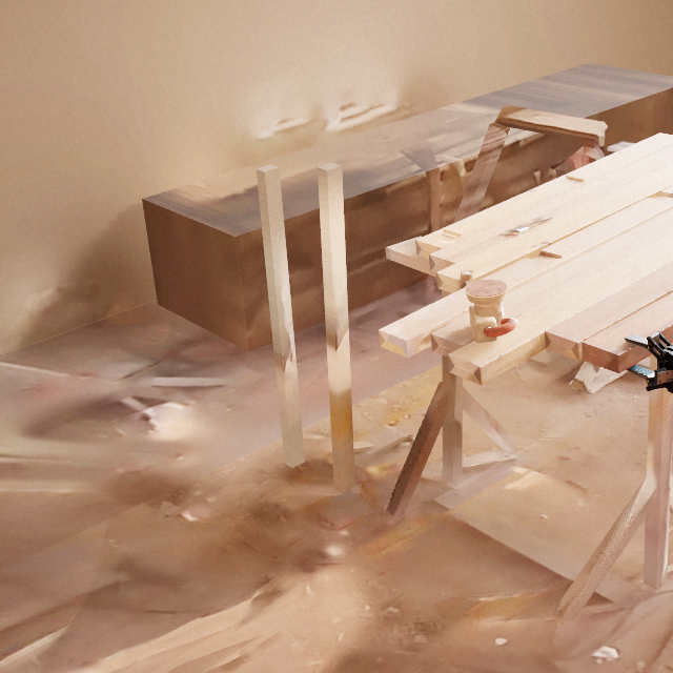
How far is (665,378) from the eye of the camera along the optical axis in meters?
2.523

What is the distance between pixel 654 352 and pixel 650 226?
0.728 meters

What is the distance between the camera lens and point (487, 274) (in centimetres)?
304.8

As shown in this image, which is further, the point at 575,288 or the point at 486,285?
the point at 575,288

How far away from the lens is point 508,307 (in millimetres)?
2846

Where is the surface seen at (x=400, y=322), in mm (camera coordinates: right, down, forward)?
(151, -34, 2846)

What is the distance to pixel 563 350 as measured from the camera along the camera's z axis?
2690 mm

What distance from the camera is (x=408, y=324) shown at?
283.0 cm

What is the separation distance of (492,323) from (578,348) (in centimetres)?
19.7

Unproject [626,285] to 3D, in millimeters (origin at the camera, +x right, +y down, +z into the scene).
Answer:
(694, -122, 2875)

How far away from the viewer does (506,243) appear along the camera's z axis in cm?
319.8

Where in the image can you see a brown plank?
(569, 338)

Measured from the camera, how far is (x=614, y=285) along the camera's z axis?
288.3 cm

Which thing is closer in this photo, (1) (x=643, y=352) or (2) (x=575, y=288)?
(1) (x=643, y=352)

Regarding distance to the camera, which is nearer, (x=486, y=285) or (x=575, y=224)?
(x=486, y=285)

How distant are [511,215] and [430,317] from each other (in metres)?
0.661

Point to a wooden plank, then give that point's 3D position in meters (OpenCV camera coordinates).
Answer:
[572, 200], at (0.673, -0.388, 3.422)

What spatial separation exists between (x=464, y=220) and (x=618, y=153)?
2.209 ft

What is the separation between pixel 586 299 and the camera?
2.835 metres
